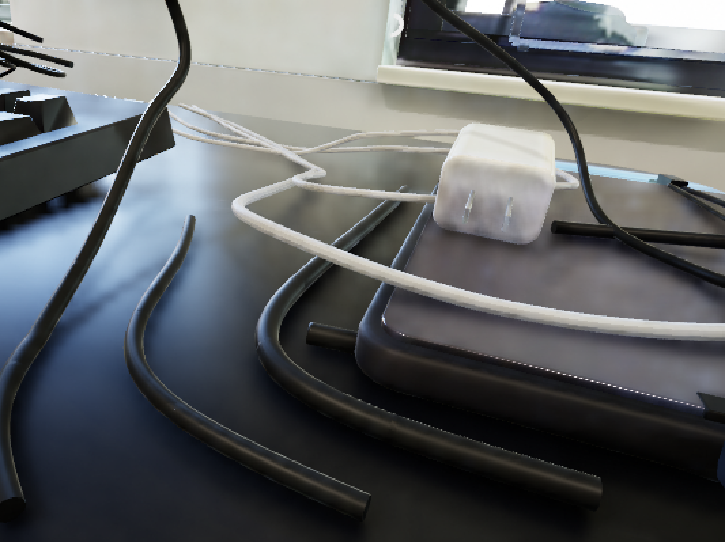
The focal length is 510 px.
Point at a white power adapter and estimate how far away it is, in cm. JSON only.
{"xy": [494, 194], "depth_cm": 17.4}
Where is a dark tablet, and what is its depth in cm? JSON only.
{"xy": [626, 398], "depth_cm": 10.4}
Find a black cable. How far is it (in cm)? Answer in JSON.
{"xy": [486, 457], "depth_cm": 9.3}
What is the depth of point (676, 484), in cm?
9.9
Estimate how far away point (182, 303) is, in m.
0.147
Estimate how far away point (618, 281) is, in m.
0.156
